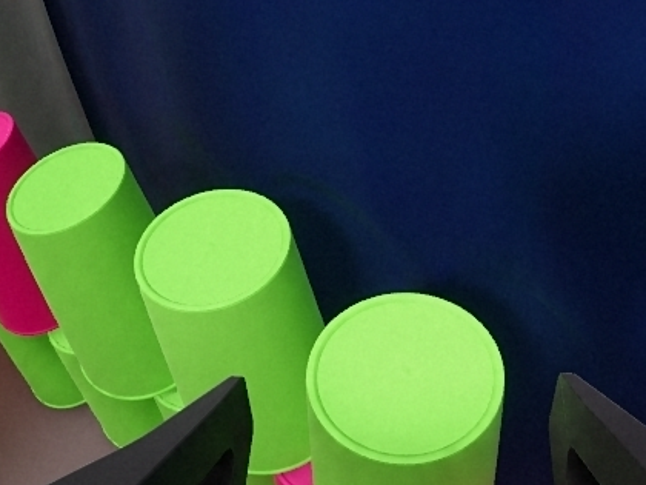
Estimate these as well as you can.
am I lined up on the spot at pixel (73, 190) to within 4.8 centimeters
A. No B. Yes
A
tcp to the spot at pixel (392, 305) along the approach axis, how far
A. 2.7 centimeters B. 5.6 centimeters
A
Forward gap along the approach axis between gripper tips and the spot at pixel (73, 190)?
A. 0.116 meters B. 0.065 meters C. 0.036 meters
B
